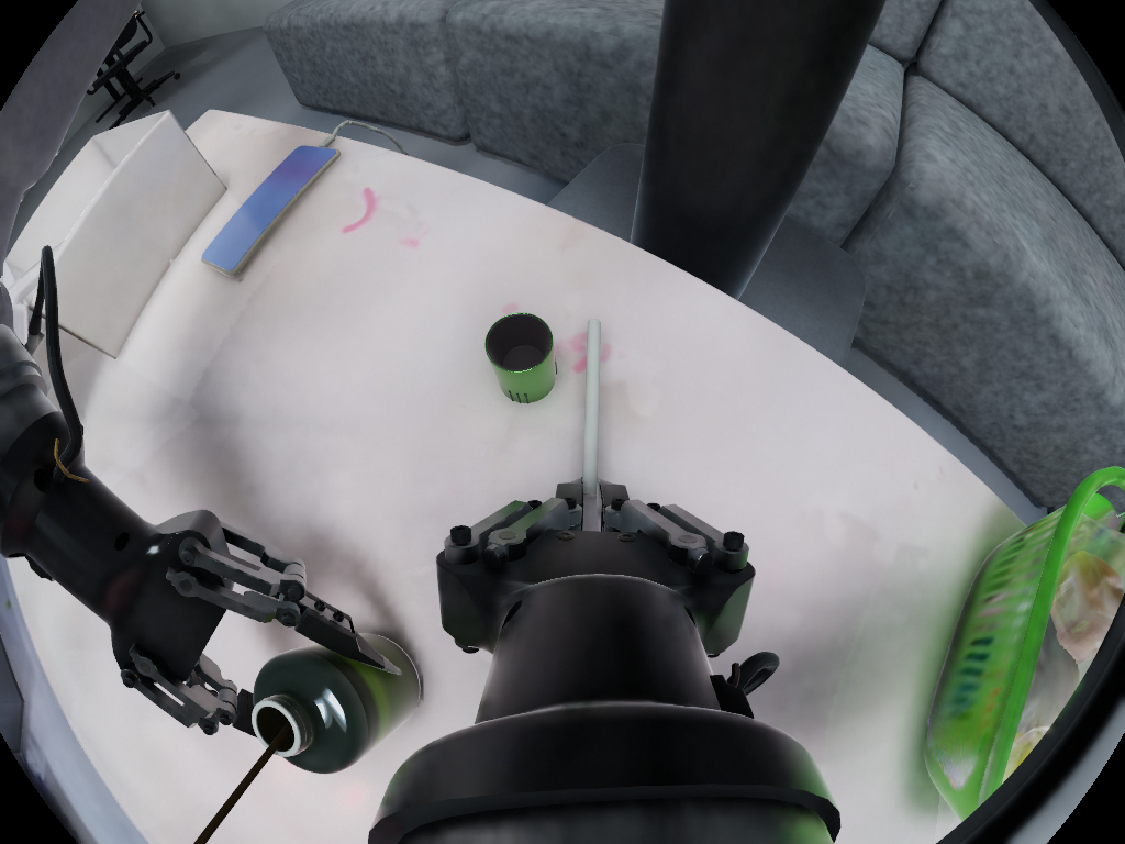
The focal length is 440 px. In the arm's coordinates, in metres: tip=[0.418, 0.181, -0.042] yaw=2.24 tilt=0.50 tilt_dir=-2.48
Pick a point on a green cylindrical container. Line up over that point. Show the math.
Green cylindrical container: at (511, 346)
Where the gripper would land: (588, 484)
Gap right in the image ~ -0.046 m
Gap up in the image ~ 0.076 m
Image right, in the arm's axes = (cos(yaw), sin(yaw)) = (cos(2.24), sin(2.24)) = (-0.620, 0.784)
Image up, in the arm's axes = (-sin(yaw), cos(yaw)) = (-0.784, -0.620)
Move = gap right * image right + gap up * image up = -0.046 * (-0.620, 0.784) + 0.076 * (-0.784, -0.620) = (-0.031, -0.083) m
New position = tip + move = (0.418, 0.181) + (-0.031, -0.083) = (0.387, 0.098) m
Length of the move = sqrt((-0.031)**2 + (-0.083)**2) = 0.089 m
Already lined up (within 0.02 m)? 0.089 >= 0.02, so no
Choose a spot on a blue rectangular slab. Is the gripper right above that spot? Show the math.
Blue rectangular slab: at (298, 166)
Where the gripper would land: (588, 484)
Gap right in the image ~ -0.292 m
Gap up in the image ~ 0.300 m
Image right, in the arm's axes = (cos(yaw), sin(yaw)) = (cos(2.24), sin(2.24)) = (-0.620, 0.784)
Image up, in the arm's axes = (-sin(yaw), cos(yaw)) = (-0.784, -0.620)
Move = gap right * image right + gap up * image up = -0.292 * (-0.620, 0.784) + 0.300 * (-0.784, -0.620) = (-0.054, -0.415) m
New position = tip + move = (0.418, 0.181) + (-0.054, -0.415) = (0.364, -0.234) m
Length of the move = sqrt((-0.054)**2 + (-0.415)**2) = 0.418 m
Lined up (within 0.02 m)? 0.418 >= 0.02, so no
